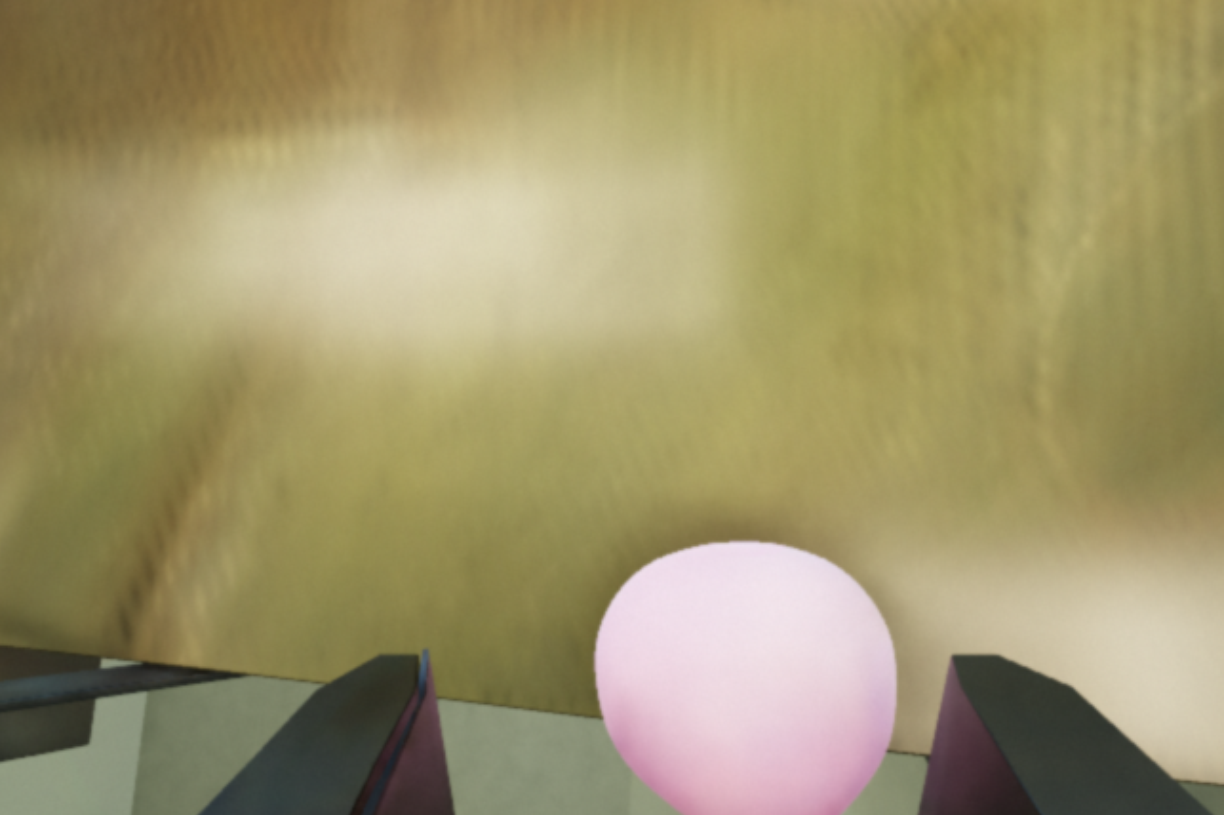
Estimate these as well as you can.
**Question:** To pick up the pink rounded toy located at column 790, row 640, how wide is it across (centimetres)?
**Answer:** Something like 3.8 cm.

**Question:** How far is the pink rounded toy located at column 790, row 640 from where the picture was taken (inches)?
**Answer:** 3.2 in from the camera.

